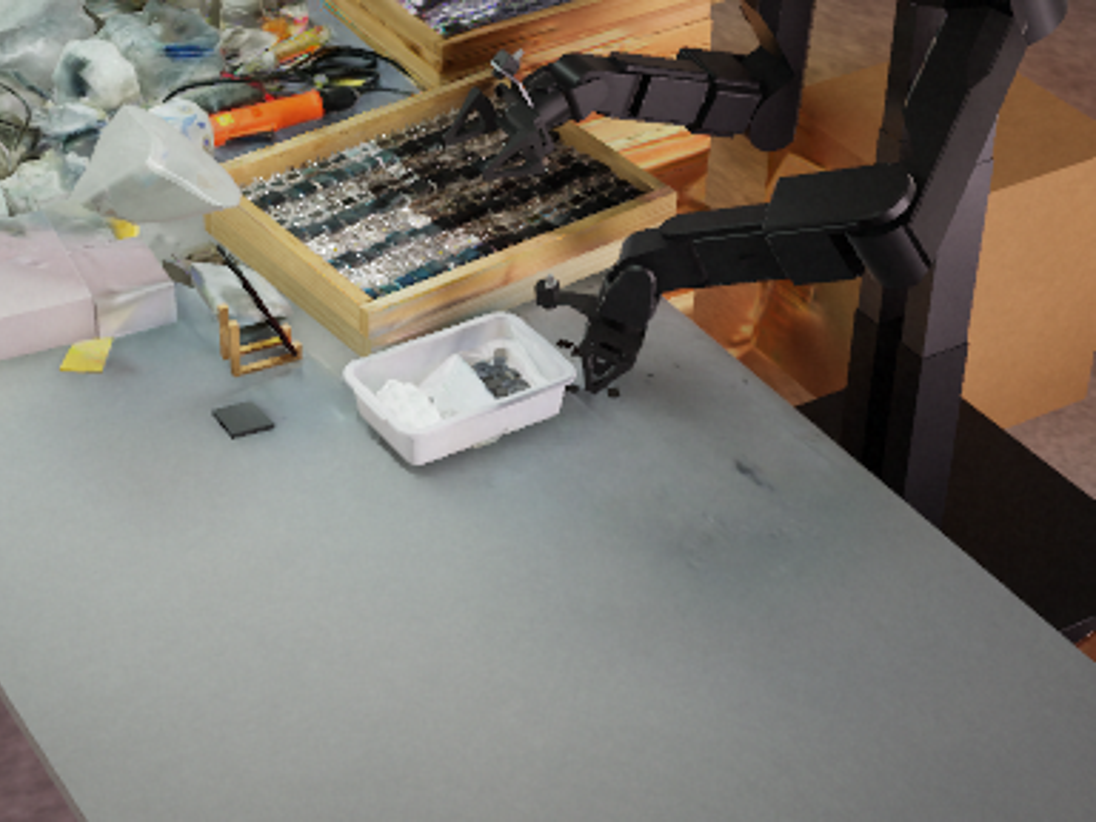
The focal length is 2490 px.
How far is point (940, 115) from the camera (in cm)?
270.4
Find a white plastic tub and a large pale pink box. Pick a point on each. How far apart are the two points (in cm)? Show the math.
White plastic tub: at (552, 363), depth ≈ 294.1 cm
Large pale pink box: at (18, 309), depth ≈ 303.3 cm
Gap in the image plane ≈ 64.6 cm
Depth gap = 303.3 - 294.1 = 9.2 cm
Distance = √(gap in the image plane² + depth gap²) = √(64.6² + 9.2²) = 65.3 cm
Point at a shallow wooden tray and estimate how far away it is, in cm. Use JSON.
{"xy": [361, 309], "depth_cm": 299.5}
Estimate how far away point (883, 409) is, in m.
3.50
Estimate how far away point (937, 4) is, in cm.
292.0
